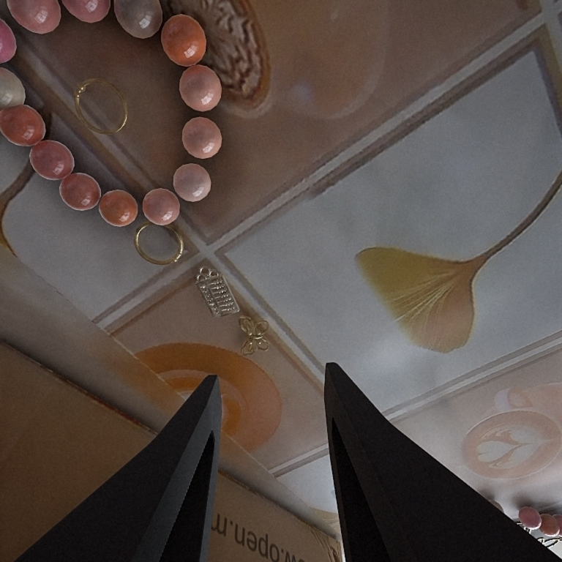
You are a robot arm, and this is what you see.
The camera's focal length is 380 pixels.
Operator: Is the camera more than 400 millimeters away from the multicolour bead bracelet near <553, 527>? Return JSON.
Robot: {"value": false}
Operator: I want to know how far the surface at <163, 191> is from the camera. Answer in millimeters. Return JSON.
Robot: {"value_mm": 101}
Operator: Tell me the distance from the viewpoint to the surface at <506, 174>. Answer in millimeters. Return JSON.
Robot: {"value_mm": 106}
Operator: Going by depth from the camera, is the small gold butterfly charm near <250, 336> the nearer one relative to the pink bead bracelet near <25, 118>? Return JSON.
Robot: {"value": false}
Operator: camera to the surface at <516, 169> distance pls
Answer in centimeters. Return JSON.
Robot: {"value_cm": 10.5}
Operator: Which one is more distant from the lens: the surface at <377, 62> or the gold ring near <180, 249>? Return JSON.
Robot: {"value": "gold ring near <180, 249>"}
